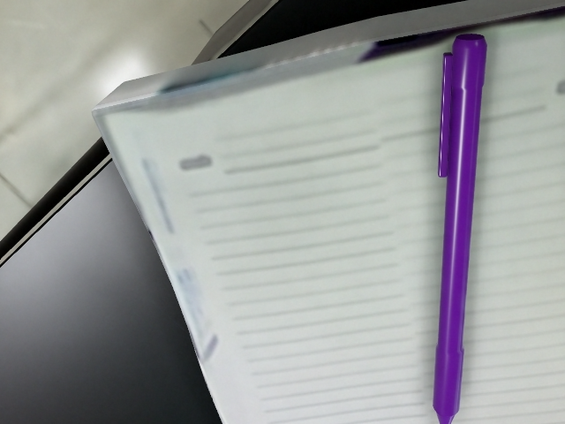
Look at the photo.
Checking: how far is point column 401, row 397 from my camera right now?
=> 23.5 centimeters
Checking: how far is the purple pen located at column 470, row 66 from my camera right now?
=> 16.7 centimeters
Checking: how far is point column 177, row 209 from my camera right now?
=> 20.4 centimeters
